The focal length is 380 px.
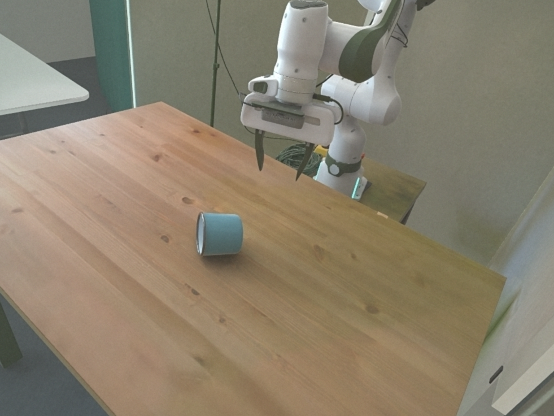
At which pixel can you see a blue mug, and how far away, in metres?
(228,230), 0.728 metres

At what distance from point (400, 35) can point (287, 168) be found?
47.8 cm

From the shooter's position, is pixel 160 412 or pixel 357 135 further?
pixel 357 135

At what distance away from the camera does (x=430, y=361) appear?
2.122ft

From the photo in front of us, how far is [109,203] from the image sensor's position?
85.1cm

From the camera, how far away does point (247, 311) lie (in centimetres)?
67.2

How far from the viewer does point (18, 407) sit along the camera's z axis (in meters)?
1.166

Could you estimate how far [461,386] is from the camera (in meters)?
0.618

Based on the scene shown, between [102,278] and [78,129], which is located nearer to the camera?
[102,278]

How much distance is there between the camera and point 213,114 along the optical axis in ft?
4.822

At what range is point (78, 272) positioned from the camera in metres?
0.683

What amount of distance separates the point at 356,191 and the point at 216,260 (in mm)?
717

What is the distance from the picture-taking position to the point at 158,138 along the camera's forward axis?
1133mm

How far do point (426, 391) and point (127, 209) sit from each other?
0.686 m

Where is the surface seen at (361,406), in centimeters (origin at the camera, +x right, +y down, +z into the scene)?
(12.7, 29.7, 56.4)

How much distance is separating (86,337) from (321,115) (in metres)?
0.570

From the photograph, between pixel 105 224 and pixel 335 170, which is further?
pixel 335 170

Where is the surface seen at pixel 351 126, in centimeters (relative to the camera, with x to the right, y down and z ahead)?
(23.3, -25.6, 118.4)
